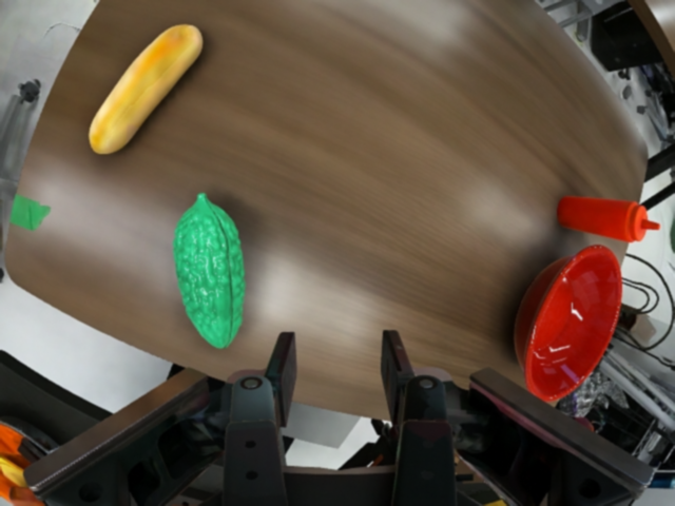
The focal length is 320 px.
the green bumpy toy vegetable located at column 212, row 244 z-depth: 6.6 inches
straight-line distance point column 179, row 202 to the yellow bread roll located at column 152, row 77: 3.3 inches
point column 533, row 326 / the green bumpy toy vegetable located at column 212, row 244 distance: 9.3 inches
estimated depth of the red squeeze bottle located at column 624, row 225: 7.5 inches
